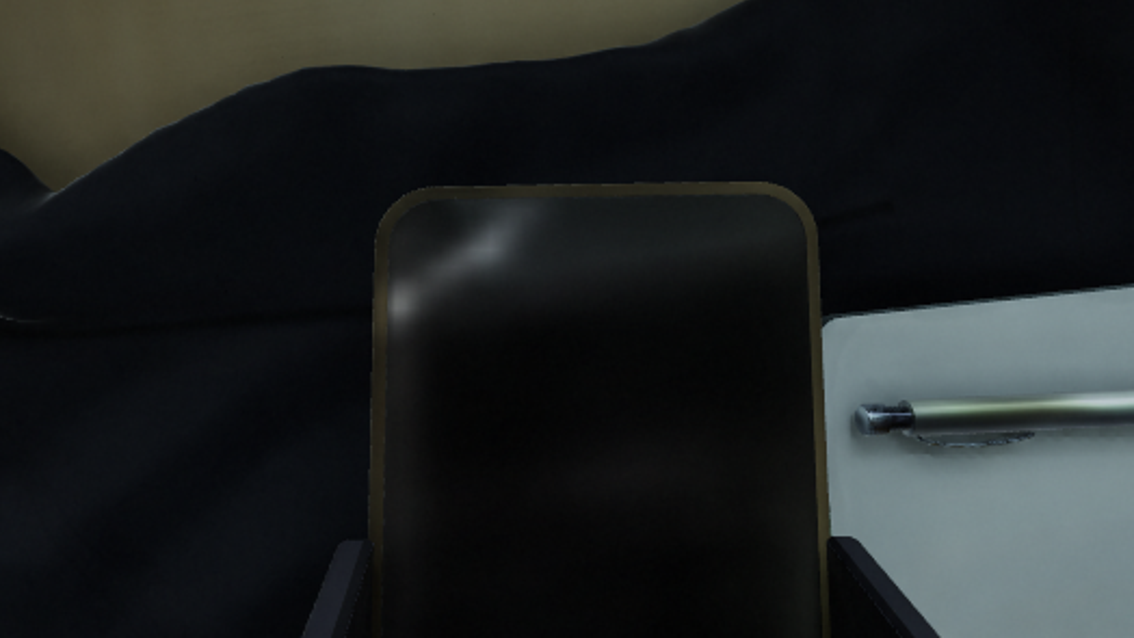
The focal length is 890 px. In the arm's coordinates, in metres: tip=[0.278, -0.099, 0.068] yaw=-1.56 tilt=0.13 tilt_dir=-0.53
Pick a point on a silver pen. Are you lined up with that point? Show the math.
Silver pen: pixel (1106, 405)
Going straight down, the gripper lands at: (550, 476)
Offset right in the image ≈ 0.148 m
Offset up in the image ≈ 0.013 m
Image right, in the arm's axes = (cos(yaw), sin(yaw)) = (cos(-1.56), sin(-1.56)) = (0.011, -1.000)
Image up, in the arm's axes = (-sin(yaw), cos(yaw)) = (1.000, 0.011)
Move = offset right · image right + offset up · image up = 0.148 · (0.011, -1.000) + 0.013 · (1.000, 0.011) = (0.015, -0.148) m
Goal = tip + move = (0.278, -0.099) + (0.015, -0.148) = (0.293, -0.247) m
Distance to move = √(0.015² + (-0.148)²) = 0.149 m
Lined up (within 0.02 m)? 0.149 ≥ 0.02, so no
